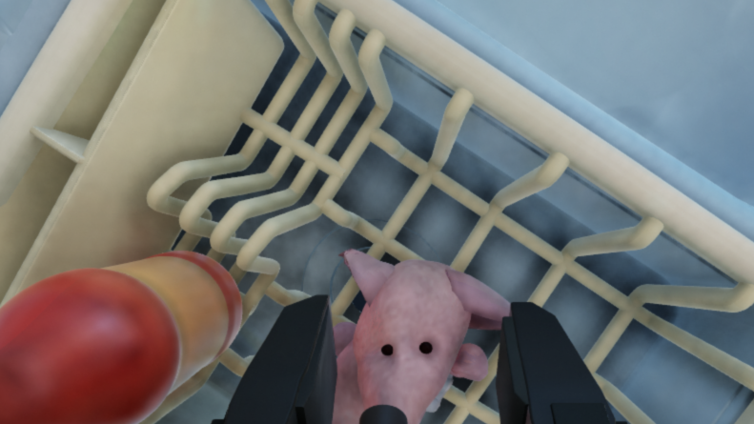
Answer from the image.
The yellow dish rack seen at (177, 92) sideways from the fingers: how far?
A. 2.3 in to the right
B. 2.3 in to the left
Answer: B
Point (565, 221) sideways from the fingers: how far?
A. 1.9 in to the left
B. 1.9 in to the right
Answer: B
Advance the TCP 0.6 in along its approach direction: would it remain short of the yellow dish rack?
A. Yes
B. No
Answer: A
